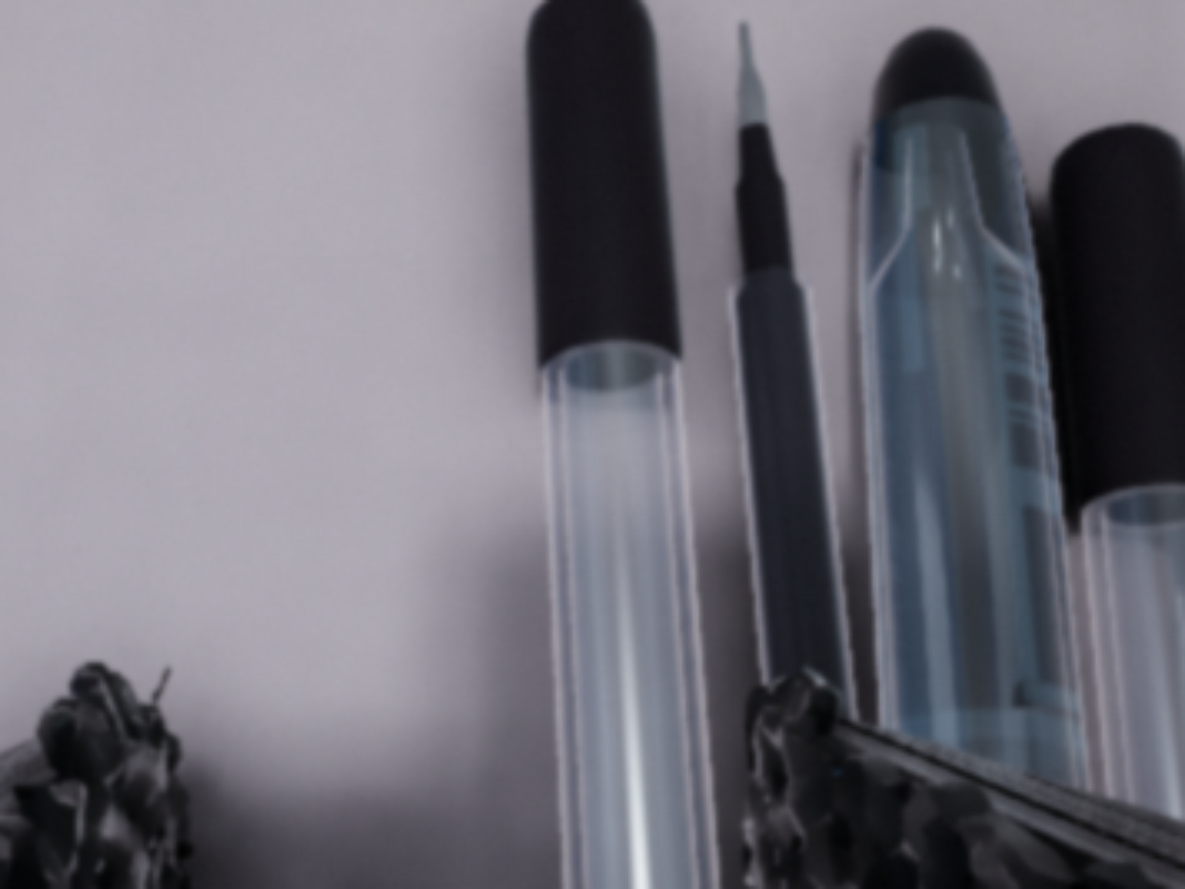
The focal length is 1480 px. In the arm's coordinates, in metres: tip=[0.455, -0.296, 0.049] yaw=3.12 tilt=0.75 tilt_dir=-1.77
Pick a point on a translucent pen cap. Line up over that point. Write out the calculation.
Translucent pen cap: at (953, 191)
Going straight down, the gripper lands at: (427, 831)
Error right in the picture ≈ 0.035 m
Error up in the picture ≈ 0.042 m
Picture right, in the arm's axes = (cos(yaw), sin(yaw)) = (cos(3.12), sin(3.12)) = (-1.000, 0.022)
Picture up, in the arm's axes = (-sin(yaw), cos(yaw)) = (-0.022, -1.000)
Move = error right * picture right + error up * picture up = 0.035 * (-1.000, 0.022) + 0.042 * (-0.022, -1.000) = (-0.036, -0.041) m
Goal = tip + move = (0.455, -0.296) + (-0.036, -0.041) = (0.419, -0.337) m
Distance to move = sqrt((-0.036)^2 + (-0.041)^2) = 0.055 m
Lined up before moving (within 0.02 m)? 0.055 >= 0.02, so no
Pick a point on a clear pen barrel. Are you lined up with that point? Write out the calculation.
Clear pen barrel: at (604, 347)
Going straight down, the gripper lands at: (427, 831)
Error right in the picture ≈ 0.010 m
Error up in the picture ≈ 0.029 m
Picture right, in the arm's axes = (cos(yaw), sin(yaw)) = (cos(3.12), sin(3.12)) = (-1.000, 0.022)
Picture up, in the arm's axes = (-sin(yaw), cos(yaw)) = (-0.022, -1.000)
Move = error right * picture right + error up * picture up = 0.010 * (-1.000, 0.022) + 0.029 * (-0.022, -1.000) = (-0.011, -0.029) m
Goal = tip + move = (0.455, -0.296) + (-0.011, -0.029) = (0.444, -0.325) m
Distance to move = sqrt((-0.011)^2 + (-0.029)^2) = 0.031 m
Lined up (within 0.02 m)? 0.031 >= 0.02, so no
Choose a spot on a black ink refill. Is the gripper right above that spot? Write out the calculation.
Black ink refill: at (783, 337)
Going straight down, the gripper lands at: (427, 831)
Error right in the picture ≈ 0.024 m
Error up in the picture ≈ 0.034 m
Picture right, in the arm's axes = (cos(yaw), sin(yaw)) = (cos(3.12), sin(3.12)) = (-1.000, 0.022)
Picture up, in the arm's axes = (-sin(yaw), cos(yaw)) = (-0.022, -1.000)
Move = error right * picture right + error up * picture up = 0.024 * (-1.000, 0.022) + 0.034 * (-0.022, -1.000) = (-0.025, -0.033) m
Goal = tip + move = (0.455, -0.296) + (-0.025, -0.033) = (0.430, -0.329) m
Distance to move = sqrt((-0.025)^2 + (-0.033)^2) = 0.041 m
Lined up (within 0.02 m)? 0.041 >= 0.02, so no
